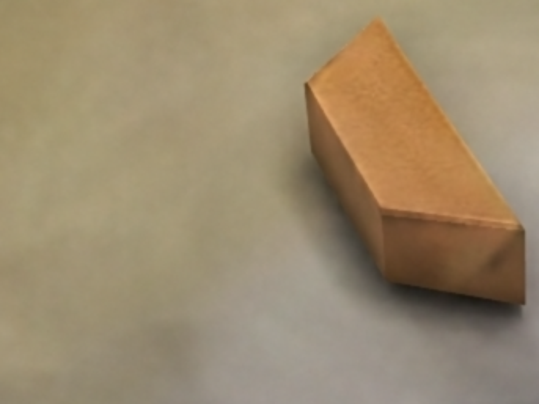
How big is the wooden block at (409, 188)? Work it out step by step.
Real size ≈ 5.5 cm
Opposite edges: (325, 64), (485, 298)
Apparent size = √((485 − 325)² + (298 − 64)²) = 283 px
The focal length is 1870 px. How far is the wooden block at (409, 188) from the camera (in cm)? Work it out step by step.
Distance from the camera = focal length × real size ÷ apparent size = 1870 × 5.5 ÷ 283 = 36.3 cm
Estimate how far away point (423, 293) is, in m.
0.344
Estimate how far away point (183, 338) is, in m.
0.334
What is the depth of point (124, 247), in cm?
34.8
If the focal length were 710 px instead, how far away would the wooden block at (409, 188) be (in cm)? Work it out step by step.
Distance from the camera = focal length × real size ÷ apparent size = 710 × 5.5 ÷ 283 = 13.8 cm
